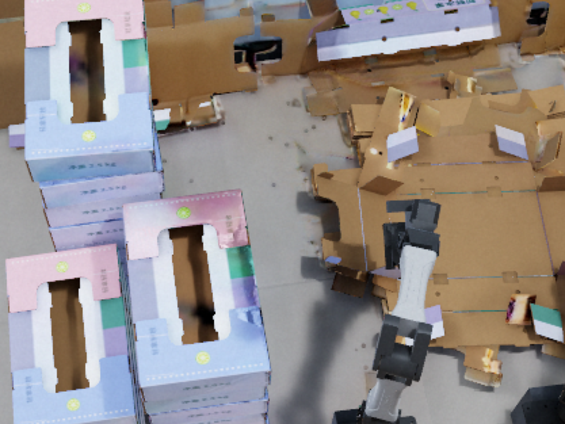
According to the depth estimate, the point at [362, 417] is 221 centimetres from the camera.
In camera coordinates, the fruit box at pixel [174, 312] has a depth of 202 centimetres.
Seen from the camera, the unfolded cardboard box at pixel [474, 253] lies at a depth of 268 centimetres.
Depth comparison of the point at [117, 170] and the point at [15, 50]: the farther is the point at [15, 50].
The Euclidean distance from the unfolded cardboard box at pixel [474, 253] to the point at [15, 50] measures 133 centimetres.
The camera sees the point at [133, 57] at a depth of 207 centimetres.
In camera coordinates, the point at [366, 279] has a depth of 264 centimetres.
